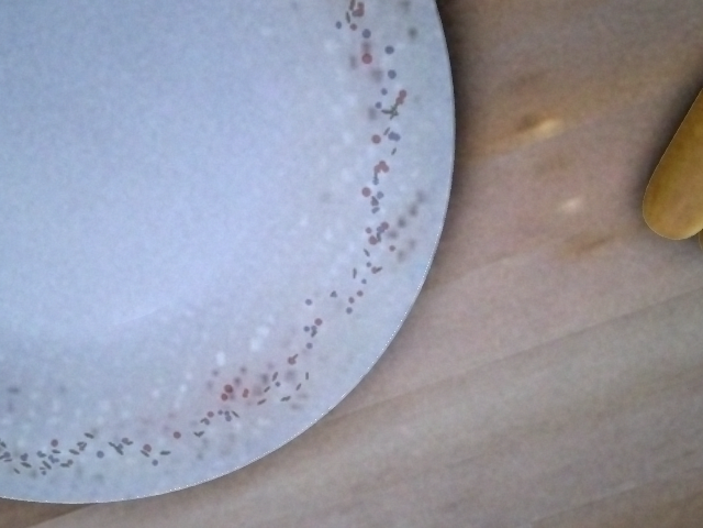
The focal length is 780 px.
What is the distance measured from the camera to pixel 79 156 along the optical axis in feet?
0.849

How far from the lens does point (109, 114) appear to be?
0.255 m

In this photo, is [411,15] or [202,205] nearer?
[411,15]

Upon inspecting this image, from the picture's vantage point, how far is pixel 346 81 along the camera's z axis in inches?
9.63

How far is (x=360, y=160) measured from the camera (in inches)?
9.88

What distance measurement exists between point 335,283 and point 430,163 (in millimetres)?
52

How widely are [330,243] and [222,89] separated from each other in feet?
0.202

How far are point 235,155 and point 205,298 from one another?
5.2 centimetres

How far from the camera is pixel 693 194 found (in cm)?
24.4

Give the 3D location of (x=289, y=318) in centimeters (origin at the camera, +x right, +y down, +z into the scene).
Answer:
(-2.1, 1.9, 26.8)

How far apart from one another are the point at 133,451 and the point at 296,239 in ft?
0.319

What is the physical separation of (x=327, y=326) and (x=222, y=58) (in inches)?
3.73

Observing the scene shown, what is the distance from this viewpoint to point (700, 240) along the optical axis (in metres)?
0.262

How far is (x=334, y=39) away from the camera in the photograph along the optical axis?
0.790 feet

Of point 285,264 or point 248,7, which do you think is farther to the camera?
point 285,264

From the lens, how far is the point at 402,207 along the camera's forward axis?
252 millimetres

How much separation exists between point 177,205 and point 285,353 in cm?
6.3

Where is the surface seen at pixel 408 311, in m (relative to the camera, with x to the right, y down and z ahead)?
(0.019, 0.016, 0.260)

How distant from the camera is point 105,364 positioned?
279 mm

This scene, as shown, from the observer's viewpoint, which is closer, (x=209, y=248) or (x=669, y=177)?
(x=669, y=177)

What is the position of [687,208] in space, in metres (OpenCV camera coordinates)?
(0.106, -0.018, 0.245)
